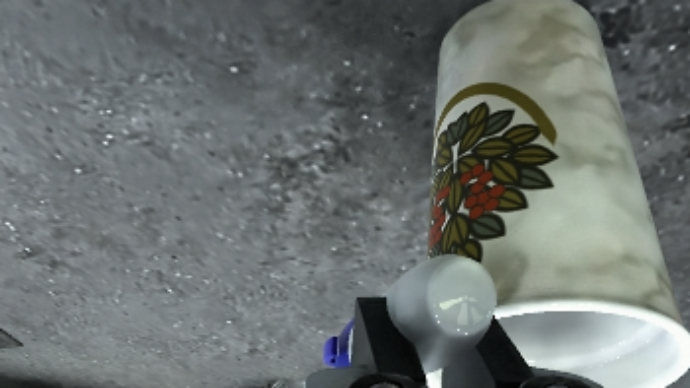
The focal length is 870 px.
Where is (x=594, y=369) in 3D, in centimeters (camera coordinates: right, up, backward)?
(9.4, -6.7, -33.6)

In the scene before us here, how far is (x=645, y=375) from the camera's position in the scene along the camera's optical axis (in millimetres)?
318

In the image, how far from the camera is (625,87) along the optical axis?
0.407m

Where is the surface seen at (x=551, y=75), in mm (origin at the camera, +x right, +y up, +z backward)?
(74, 42, -328)

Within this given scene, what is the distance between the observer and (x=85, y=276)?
0.565 metres

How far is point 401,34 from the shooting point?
38.0 cm

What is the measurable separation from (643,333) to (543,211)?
0.220ft

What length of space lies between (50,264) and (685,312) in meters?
0.416

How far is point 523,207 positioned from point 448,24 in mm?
113

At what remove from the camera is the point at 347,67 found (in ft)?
1.303

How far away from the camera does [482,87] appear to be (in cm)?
33.4

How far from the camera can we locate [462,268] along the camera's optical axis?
14.0cm

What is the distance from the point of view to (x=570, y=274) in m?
0.274

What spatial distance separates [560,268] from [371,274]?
0.285m

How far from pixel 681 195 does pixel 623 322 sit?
0.173m

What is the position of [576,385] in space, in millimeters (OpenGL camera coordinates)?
(35, -29, -133)

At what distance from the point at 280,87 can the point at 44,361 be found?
401mm

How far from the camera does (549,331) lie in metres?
0.344
